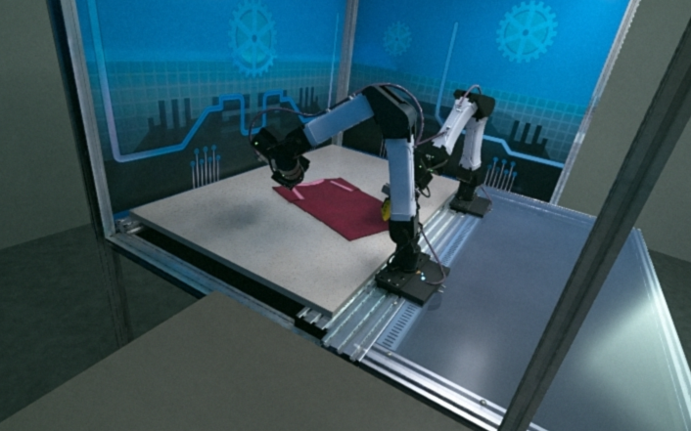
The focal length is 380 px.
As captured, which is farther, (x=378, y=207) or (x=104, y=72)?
(x=378, y=207)

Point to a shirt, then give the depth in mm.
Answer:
(352,217), 1230 mm

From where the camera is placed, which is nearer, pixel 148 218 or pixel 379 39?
pixel 148 218

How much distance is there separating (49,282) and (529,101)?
2415 mm

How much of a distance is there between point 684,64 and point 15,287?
2502 millimetres

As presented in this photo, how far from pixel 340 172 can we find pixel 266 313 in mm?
871

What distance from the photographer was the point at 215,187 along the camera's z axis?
52.21 inches

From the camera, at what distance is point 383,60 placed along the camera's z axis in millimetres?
1772

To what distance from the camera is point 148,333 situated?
0.691 metres

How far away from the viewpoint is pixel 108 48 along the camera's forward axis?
3.135 ft

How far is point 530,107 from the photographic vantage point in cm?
152.0

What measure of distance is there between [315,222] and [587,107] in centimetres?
113.9

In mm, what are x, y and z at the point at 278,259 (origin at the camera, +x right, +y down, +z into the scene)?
(-172, 114, 972)

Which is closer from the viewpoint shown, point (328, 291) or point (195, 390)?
point (195, 390)

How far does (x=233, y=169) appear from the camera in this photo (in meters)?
1.465

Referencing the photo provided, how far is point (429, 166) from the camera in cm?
116.7

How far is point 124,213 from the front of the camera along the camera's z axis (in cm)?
113.5

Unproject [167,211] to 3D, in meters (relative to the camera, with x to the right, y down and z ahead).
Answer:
(-0.525, -0.011, 1.129)
